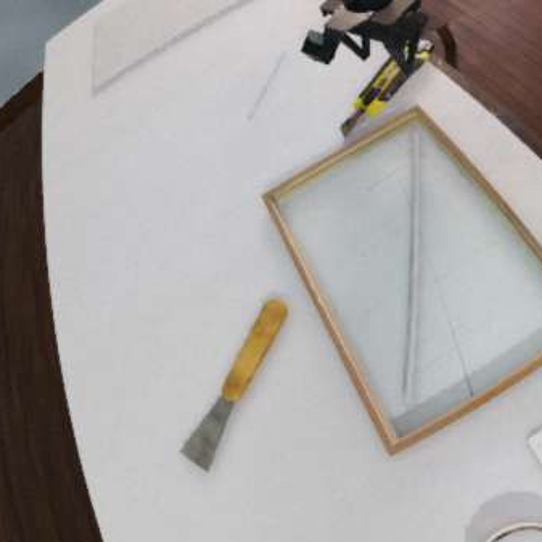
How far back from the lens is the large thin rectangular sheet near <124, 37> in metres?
Approx. 0.889 meters.
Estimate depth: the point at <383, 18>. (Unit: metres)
Approx. 0.410 meters.
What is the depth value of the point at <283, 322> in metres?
Approx. 0.463 meters.
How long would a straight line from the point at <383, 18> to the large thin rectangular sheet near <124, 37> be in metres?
Approx. 0.703 meters.
